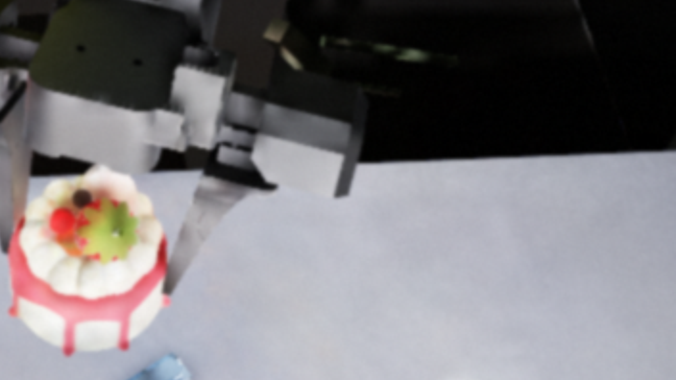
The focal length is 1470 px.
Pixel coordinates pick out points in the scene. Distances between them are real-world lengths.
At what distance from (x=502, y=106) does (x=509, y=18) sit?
0.10m

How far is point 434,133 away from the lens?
44.16 inches

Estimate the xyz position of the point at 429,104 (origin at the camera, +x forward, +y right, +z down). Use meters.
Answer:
(1.137, 0.070, -0.066)

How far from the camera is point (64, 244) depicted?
0.58 metres

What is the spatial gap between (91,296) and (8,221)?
51 millimetres

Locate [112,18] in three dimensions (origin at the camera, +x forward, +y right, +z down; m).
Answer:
(0.516, -0.080, -0.061)

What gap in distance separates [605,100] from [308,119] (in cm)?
66.3

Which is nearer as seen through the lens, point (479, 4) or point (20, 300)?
point (20, 300)

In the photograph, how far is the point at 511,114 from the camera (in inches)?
45.13

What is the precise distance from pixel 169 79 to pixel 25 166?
4.98 inches

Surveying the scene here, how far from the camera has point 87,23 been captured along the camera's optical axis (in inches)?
20.11

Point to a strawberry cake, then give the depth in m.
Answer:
[62, 279], 0.570 m

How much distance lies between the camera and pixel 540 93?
1.16 metres

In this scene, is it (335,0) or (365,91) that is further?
(335,0)

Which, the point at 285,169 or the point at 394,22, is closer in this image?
the point at 285,169

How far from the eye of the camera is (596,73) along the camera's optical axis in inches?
46.72

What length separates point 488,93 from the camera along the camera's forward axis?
45.46 inches

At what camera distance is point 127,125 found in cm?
49.0
